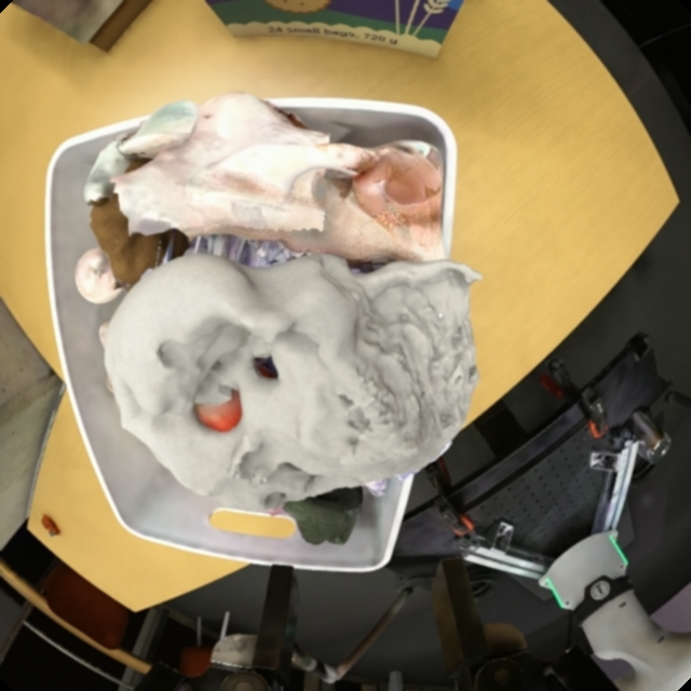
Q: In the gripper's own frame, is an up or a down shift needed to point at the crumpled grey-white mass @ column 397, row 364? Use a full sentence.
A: To aim directly at the crumpled grey-white mass @ column 397, row 364, the end effector must shift, in its own frame, up.
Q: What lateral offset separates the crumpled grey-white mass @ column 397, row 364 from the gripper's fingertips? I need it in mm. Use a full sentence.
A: With respect to the gripper tips, the lateral displacement of the crumpled grey-white mass @ column 397, row 364 is 18 millimetres right.
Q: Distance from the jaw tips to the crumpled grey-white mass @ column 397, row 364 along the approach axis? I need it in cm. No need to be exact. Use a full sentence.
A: To be level with the crumpled grey-white mass @ column 397, row 364, the gripper must still advance 8 centimetres.
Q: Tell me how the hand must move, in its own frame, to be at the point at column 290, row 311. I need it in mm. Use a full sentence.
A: Measured from the fingertips in the gripper's own frame, the point at column 290, row 311 lies 27 millimetres left, 77 millimetres up and 52 millimetres forward.
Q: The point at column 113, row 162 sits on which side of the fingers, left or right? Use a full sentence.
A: To reach the point at column 113, row 162, the hand has to go left.
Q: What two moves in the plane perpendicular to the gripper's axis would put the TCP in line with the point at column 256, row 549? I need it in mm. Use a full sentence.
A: The in-plane displacement from the gripper axis to the point at column 256, row 549 amounts to 98 millimetres left and 184 millimetres down.
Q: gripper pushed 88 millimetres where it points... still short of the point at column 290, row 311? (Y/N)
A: N.
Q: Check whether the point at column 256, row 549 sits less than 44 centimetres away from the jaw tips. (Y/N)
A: Y.
